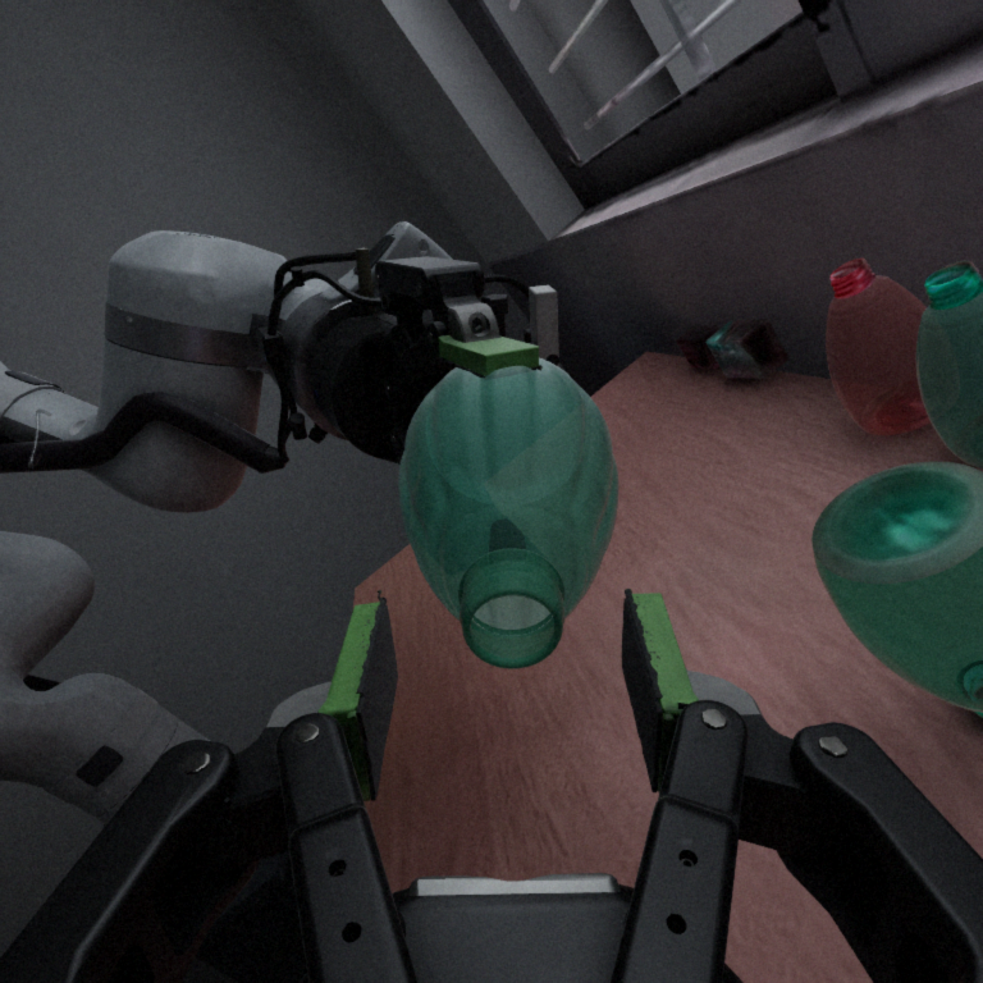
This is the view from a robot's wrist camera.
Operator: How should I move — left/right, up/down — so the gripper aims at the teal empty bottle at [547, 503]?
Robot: right: 11 millimetres / up: 21 millimetres
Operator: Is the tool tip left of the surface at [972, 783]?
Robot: yes
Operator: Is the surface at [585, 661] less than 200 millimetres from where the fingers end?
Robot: no
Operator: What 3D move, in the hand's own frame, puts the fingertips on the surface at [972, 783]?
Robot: right: 224 millimetres / down: 156 millimetres / forward: 78 millimetres
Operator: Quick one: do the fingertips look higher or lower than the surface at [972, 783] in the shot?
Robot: higher
